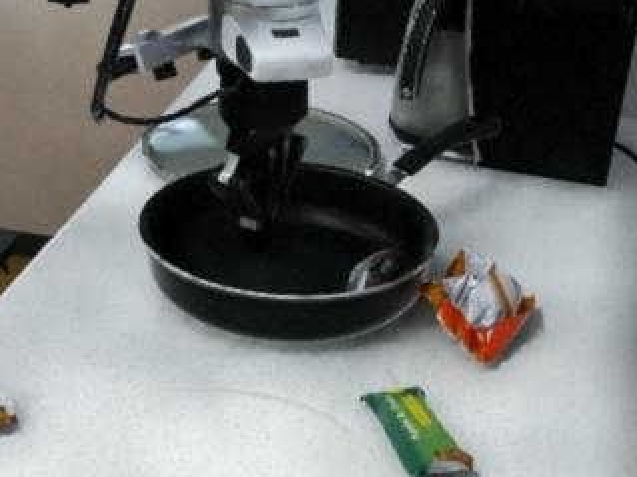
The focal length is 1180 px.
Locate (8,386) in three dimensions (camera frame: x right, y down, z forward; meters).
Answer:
(-0.247, 0.118, 0.944)

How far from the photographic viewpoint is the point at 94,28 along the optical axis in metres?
2.617

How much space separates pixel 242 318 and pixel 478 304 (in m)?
0.203

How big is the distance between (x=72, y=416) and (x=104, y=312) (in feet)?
0.516

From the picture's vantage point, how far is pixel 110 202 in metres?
1.250

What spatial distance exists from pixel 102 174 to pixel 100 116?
1969 mm

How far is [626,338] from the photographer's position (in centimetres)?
106.3

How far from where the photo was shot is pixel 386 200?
1185 millimetres

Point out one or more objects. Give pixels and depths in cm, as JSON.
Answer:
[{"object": "green snack bar", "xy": [408, 428], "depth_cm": 87.9}]

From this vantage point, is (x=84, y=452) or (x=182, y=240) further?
(x=182, y=240)

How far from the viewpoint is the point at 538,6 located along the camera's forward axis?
1.298 m

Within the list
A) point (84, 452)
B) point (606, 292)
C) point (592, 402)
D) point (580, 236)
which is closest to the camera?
point (84, 452)

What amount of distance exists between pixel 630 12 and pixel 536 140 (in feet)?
0.571

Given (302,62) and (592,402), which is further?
(592,402)

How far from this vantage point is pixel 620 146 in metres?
1.461

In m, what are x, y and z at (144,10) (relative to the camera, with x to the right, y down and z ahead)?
(-0.371, -0.485, 2.576)

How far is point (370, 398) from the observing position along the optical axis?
0.929 meters

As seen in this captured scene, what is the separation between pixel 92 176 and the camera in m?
2.782
